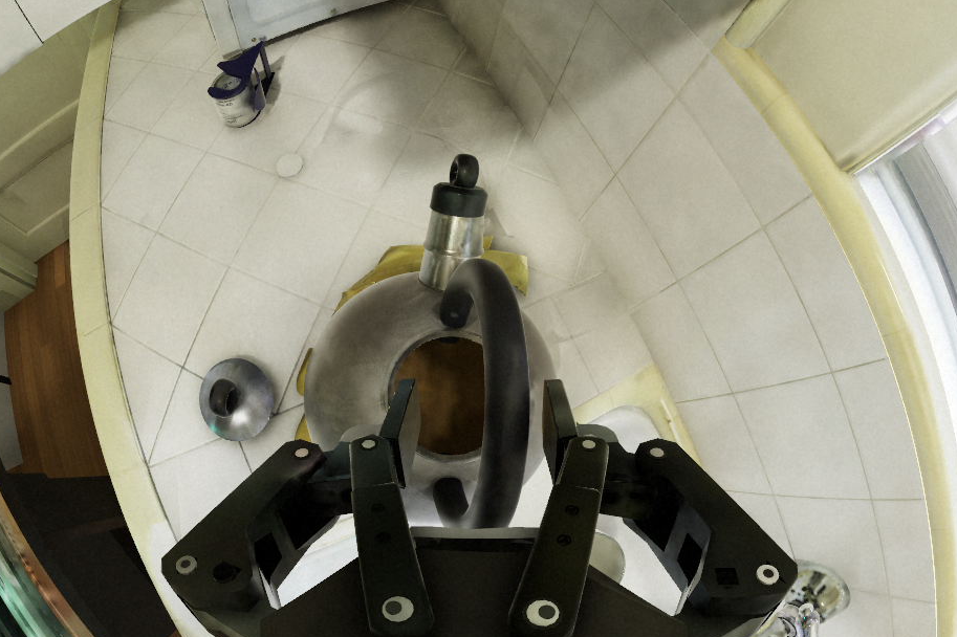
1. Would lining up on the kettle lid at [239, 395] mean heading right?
no
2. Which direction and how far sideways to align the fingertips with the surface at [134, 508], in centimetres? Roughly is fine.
Close to 34 cm to the left.
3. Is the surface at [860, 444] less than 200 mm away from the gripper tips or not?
no
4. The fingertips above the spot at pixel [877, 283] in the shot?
No.
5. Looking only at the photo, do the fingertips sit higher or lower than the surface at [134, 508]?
In the photo, the fingertips appear higher than the surface at [134, 508].
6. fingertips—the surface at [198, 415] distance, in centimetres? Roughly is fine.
32 cm from the fingertips.
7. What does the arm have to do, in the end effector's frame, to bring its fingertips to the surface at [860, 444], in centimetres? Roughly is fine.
Go 26 cm to the right, 7 cm down and 3 cm forward.
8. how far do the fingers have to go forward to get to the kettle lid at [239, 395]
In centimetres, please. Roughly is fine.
About 14 cm.
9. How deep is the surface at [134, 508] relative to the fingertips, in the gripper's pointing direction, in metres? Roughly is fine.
About 0.06 m along the axis.
